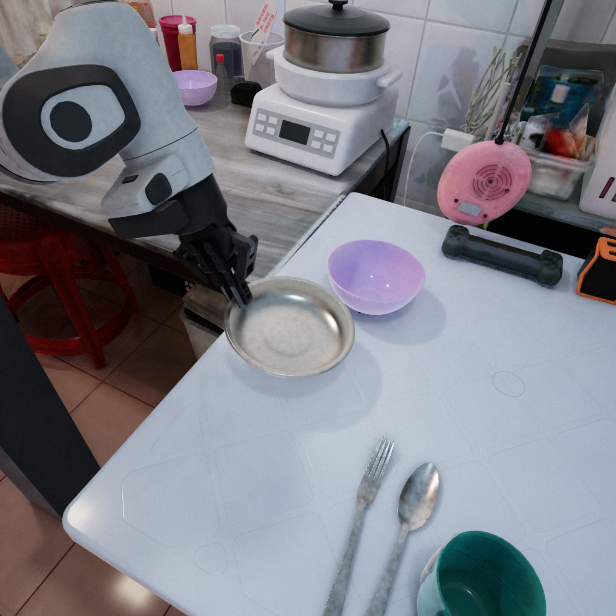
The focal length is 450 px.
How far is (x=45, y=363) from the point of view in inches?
60.68

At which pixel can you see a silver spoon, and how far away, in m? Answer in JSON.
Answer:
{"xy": [414, 504], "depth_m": 0.499}

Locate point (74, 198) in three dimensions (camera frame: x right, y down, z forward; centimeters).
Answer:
(-46.9, -22.1, 91.0)

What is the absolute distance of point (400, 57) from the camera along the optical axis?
1.24m

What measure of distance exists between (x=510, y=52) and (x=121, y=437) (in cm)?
149.1

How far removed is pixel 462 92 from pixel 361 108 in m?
0.40

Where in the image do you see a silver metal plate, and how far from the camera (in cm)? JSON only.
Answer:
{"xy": [285, 332], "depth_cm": 60.3}

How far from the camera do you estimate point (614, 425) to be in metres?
0.59

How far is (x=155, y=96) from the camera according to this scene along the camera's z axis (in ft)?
1.43

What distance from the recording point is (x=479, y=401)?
608mm

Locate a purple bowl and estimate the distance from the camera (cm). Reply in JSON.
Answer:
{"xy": [349, 265], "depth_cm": 75.2}

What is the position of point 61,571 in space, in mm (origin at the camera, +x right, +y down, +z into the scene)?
(-601, 641, 1106)

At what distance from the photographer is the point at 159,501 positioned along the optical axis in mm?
486

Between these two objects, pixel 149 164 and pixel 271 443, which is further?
pixel 271 443

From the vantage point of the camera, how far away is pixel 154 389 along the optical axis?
4.895ft

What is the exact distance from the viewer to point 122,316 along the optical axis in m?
1.55

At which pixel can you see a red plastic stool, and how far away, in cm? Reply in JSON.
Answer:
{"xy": [20, 229], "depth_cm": 125.6}

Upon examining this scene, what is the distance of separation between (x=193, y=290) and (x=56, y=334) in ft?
2.11

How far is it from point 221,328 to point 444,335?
32.31 inches

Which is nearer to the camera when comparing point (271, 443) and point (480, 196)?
point (271, 443)

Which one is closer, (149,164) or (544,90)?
(149,164)
